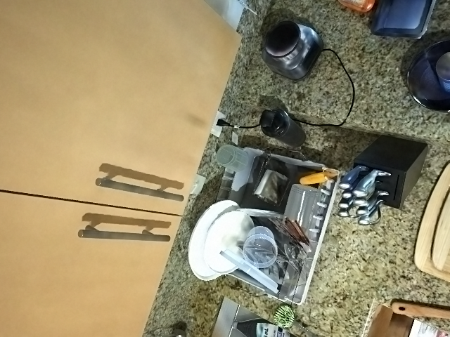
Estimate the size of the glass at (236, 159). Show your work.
True size ≈ 11.3 cm
Edges: (218, 150), (247, 165)
Size in the image = √((247 − 218)² + (165 − 150)²) = 33 px
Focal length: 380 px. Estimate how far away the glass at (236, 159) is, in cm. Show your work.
Distance = focal length × true size / size in the image = 380 × 11.3 / 33 = 130.1 cm
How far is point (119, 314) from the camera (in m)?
0.720
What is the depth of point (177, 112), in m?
0.703
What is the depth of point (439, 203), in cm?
104.8
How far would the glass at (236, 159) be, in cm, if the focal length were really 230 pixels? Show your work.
Distance = focal length × true size / size in the image = 230 × 11.3 / 33 = 78.8 cm
